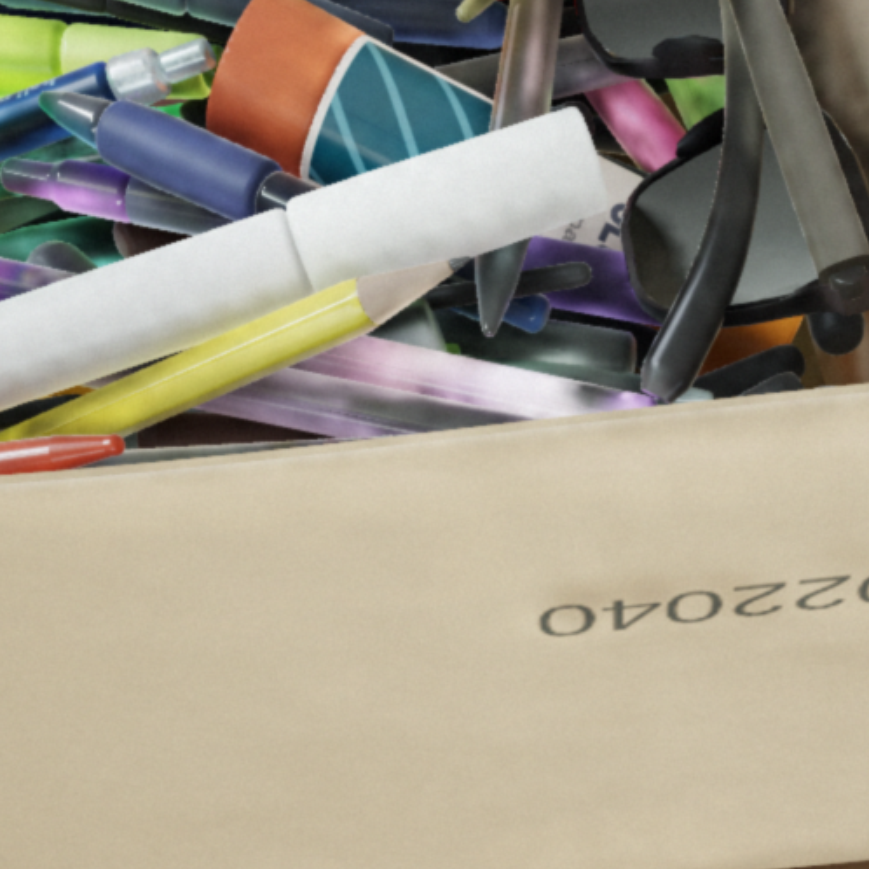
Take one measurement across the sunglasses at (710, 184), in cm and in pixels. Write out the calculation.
Physical size ≈ 3.9 cm
Edge pixels: (628, 198), (858, 159)
Size in pixels = √((858 − 628)² + (198 − 159)²) = 233 px
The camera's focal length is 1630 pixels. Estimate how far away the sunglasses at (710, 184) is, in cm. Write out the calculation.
Distance from the camera = focal length × physical size ÷ size in pixels = 1630 × 3.9 ÷ 233 = 27.3 cm
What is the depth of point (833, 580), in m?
0.192
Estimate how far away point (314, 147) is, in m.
0.266
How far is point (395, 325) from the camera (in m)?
0.243
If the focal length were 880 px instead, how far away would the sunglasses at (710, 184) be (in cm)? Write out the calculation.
Distance from the camera = focal length × physical size ÷ size in pixels = 880 × 3.9 ÷ 233 = 14.7 cm
